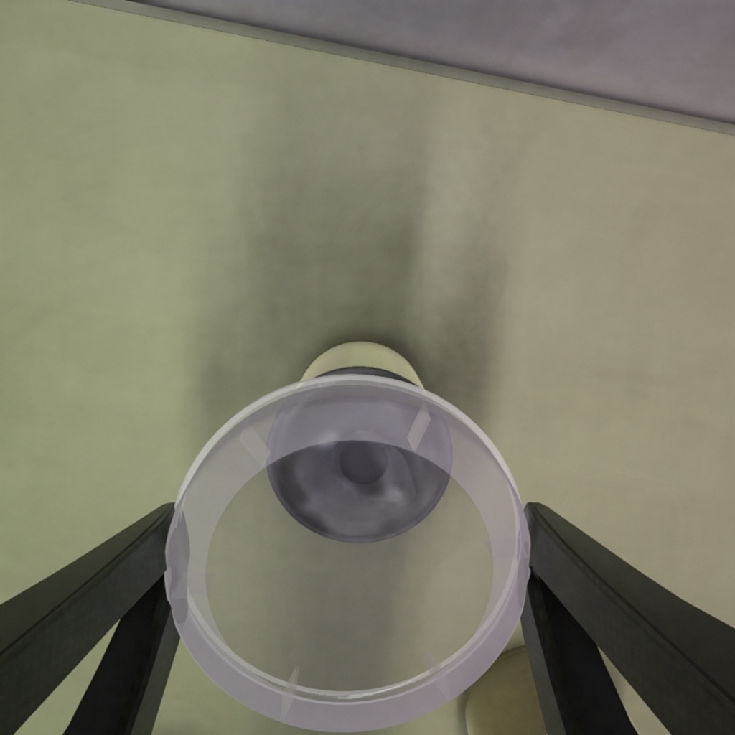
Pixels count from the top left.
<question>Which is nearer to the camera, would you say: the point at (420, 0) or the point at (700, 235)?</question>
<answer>the point at (420, 0)</answer>
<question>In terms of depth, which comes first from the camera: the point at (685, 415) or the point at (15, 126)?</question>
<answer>the point at (15, 126)</answer>
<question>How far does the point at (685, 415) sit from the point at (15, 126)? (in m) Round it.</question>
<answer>about 0.30 metres</answer>
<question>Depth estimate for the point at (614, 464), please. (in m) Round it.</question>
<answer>about 0.21 metres</answer>
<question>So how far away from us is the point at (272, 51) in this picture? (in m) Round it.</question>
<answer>about 0.17 metres</answer>
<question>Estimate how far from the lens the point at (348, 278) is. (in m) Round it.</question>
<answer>about 0.19 metres</answer>
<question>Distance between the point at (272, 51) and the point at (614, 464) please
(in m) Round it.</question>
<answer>about 0.22 metres</answer>
